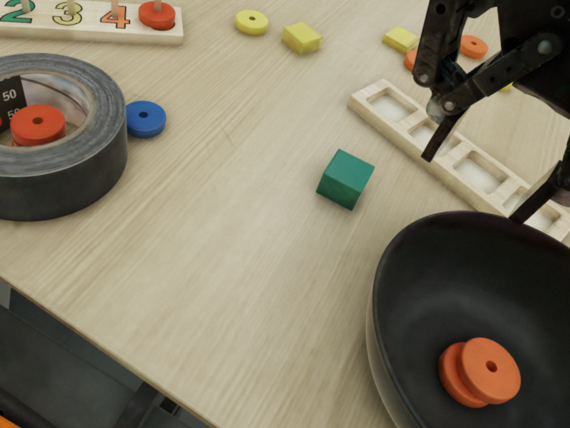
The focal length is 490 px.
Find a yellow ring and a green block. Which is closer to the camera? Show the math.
Yellow ring: pixel (259, 21), depth: about 54.0 cm
Green block: pixel (342, 173), depth: about 38.4 cm
Comparison: 38.4 < 54.0
Closer: green block
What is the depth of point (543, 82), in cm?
22.1
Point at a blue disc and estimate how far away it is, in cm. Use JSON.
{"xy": [142, 125], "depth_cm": 40.1}
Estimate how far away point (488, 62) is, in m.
0.240
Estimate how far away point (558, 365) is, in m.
0.320
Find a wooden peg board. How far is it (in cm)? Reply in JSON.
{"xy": [110, 25], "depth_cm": 48.3}
